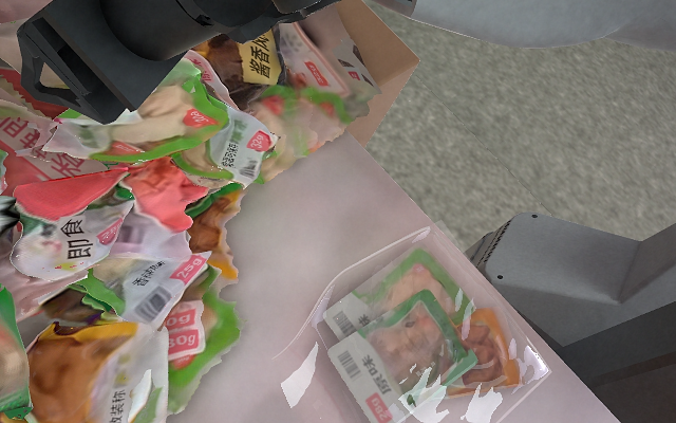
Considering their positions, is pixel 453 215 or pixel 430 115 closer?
pixel 453 215

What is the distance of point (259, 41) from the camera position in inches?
23.58

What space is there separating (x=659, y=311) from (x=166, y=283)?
717mm

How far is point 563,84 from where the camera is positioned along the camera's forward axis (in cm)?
201.3

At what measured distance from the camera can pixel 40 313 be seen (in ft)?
1.344

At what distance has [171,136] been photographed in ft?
1.449

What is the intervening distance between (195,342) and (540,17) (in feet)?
1.122

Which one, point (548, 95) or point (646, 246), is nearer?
point (646, 246)

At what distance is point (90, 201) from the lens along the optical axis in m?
0.401

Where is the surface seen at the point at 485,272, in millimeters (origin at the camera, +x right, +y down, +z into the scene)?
(282, 116, 1103)

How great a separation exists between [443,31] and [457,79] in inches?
8.12

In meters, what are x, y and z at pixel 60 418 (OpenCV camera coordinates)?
(-0.185, 0.138, 0.385)

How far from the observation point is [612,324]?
102.5 cm

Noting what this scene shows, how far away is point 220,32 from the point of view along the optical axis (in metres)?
0.299

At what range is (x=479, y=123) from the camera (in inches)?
70.43

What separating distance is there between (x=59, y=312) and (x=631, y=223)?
5.823ft

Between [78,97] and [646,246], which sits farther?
[646,246]

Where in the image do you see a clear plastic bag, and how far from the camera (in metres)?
(357, 367), 0.470 metres
